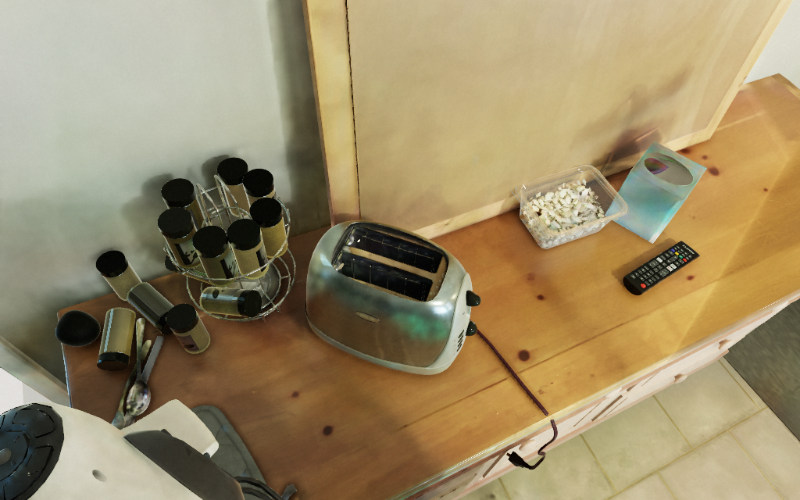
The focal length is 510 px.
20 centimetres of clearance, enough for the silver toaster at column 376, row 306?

no

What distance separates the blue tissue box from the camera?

93.2 centimetres

